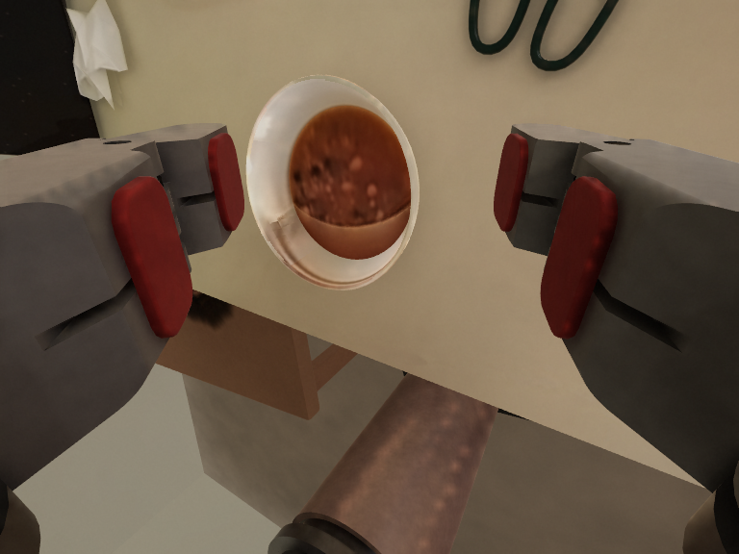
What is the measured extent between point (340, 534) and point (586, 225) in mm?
364

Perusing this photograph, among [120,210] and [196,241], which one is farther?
[196,241]

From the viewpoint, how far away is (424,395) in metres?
0.478

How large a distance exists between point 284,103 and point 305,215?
0.091 m

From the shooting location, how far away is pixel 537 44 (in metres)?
0.207

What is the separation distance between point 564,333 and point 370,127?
0.218 meters

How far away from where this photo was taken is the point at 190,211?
0.106 meters

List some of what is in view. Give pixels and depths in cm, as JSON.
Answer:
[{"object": "white bowl", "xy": [321, 149], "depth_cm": 27.4}, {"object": "dark green handled scissors", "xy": [596, 30], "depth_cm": 19.2}, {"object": "crumpled white tissue", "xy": [97, 26], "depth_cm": 39.8}]

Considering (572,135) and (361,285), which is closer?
(572,135)

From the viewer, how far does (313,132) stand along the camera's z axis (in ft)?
0.896

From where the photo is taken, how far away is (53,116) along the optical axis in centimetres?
47.8

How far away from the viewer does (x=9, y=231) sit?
0.043 meters

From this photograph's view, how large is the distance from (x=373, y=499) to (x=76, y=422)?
351 millimetres

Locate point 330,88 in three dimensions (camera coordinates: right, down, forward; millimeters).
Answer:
(-26, -126, 233)

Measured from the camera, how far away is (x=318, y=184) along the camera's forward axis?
286 millimetres

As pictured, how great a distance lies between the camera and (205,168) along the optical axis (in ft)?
0.341

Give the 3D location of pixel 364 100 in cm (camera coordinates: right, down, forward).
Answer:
(-0.4, -11.7, 22.9)

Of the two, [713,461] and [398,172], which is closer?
[713,461]
